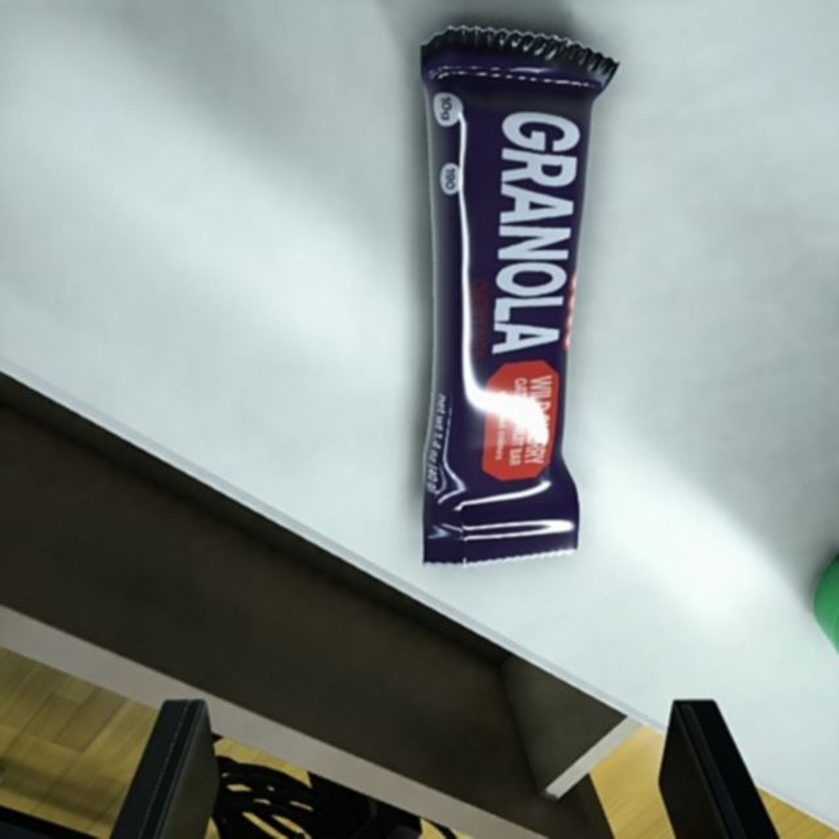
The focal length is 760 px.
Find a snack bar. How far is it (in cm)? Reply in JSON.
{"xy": [519, 180], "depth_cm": 17.5}
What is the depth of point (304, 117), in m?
0.18
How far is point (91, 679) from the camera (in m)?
0.30
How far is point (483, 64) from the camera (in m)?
0.17
